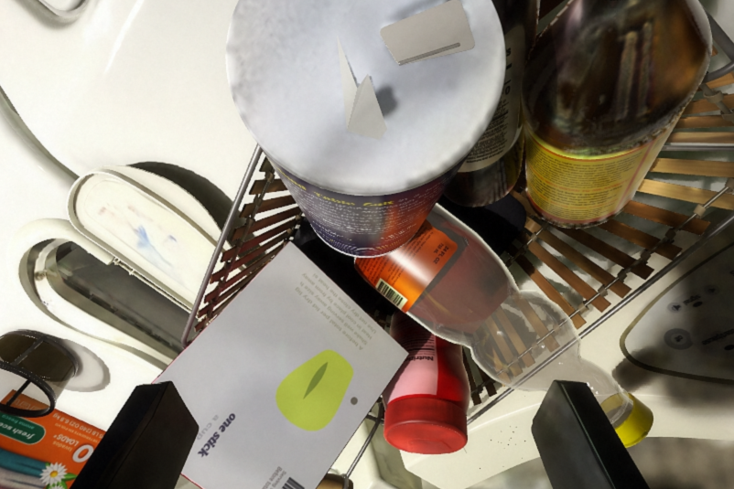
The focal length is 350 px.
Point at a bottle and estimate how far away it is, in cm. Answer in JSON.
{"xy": [626, 90], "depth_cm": 13.4}
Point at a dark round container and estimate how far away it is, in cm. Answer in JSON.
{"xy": [15, 368], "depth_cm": 34.3}
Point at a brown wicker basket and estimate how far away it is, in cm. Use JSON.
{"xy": [660, 248], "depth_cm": 23.2}
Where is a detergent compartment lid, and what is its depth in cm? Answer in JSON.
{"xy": [154, 238], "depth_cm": 30.5}
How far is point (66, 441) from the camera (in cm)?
44.6
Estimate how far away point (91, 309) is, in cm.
37.4
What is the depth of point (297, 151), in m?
0.104
